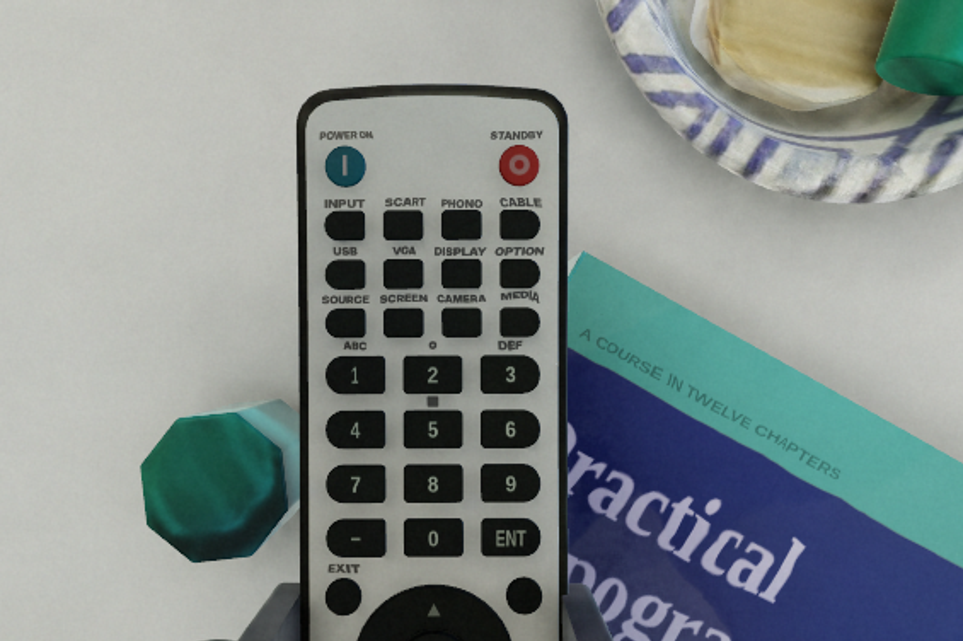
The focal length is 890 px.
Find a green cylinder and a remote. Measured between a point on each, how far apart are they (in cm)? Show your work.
Green cylinder: pixel (210, 495), depth ≈ 22.8 cm
Remote: pixel (418, 585), depth ≈ 16.1 cm
Offset across the image ≈ 5.7 cm
Depth offset = 22.8 - 16.1 = 6.7 cm
Distance = √(offset across the image² + depth offset²) = √(5.7² + 6.7²) = 8.8 cm
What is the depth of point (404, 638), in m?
0.160
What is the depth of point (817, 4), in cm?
26.4
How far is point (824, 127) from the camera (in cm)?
27.8
